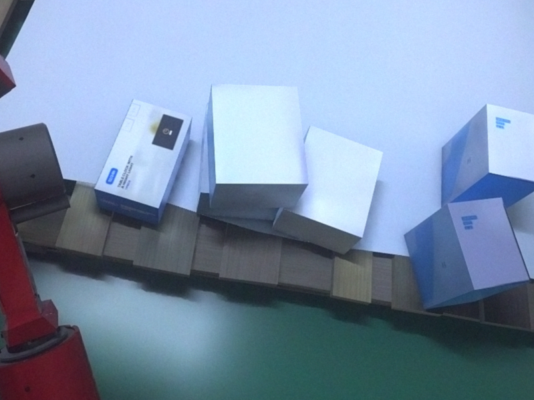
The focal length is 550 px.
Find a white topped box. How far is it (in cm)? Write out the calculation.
Location: (441, 254)
Edges: (413, 269), (514, 233)
Apparent span = √((514 - 413)² + (269 - 233)²) = 107 px
Real span ≈ 17.0 cm
Distance from the camera = focal length · real span / apparent span = 550 · 17.0 / 107 = 87.4 cm
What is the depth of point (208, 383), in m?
0.855
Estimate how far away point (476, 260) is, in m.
0.745
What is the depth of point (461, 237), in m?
0.755
